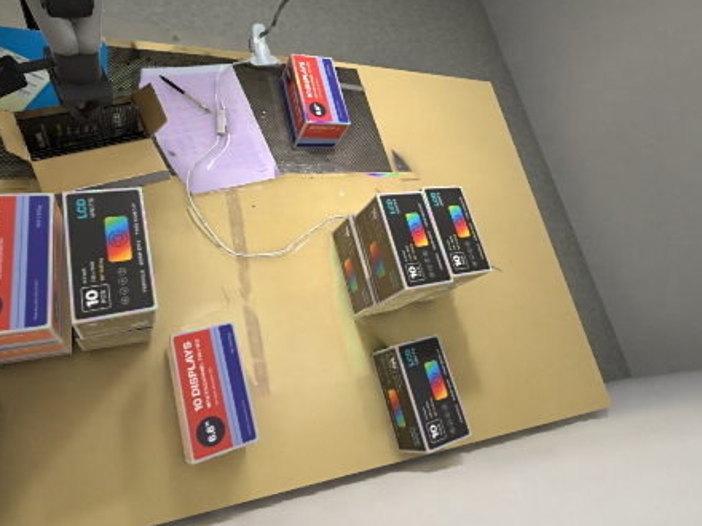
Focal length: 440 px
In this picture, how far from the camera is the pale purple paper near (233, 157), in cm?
86.9
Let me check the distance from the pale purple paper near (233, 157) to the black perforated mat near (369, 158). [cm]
31.9
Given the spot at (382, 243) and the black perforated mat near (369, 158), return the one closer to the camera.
spot at (382, 243)
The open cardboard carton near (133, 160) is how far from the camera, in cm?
67.4
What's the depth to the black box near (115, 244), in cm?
54.8
